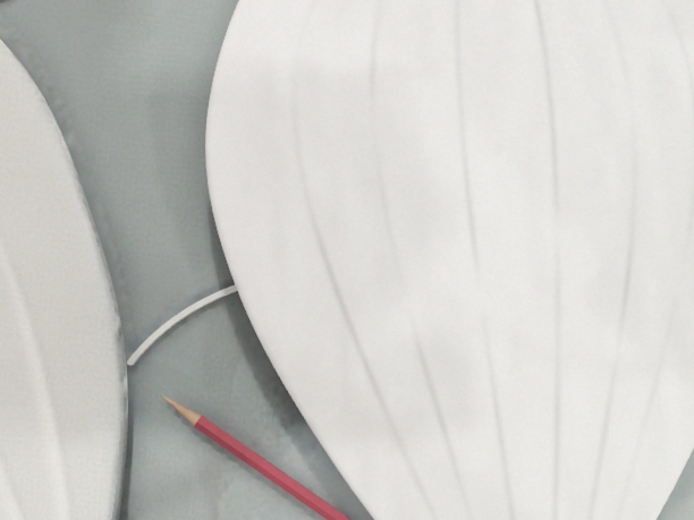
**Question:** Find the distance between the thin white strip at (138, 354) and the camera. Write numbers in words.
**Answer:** thirty centimetres

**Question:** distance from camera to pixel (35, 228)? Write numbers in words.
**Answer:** twenty-nine centimetres

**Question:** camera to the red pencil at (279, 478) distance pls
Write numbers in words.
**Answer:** thirty centimetres

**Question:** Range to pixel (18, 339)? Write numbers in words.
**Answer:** twenty-nine centimetres

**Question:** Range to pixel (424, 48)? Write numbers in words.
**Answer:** thirty centimetres

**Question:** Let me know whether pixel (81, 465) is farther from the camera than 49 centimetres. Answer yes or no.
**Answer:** no

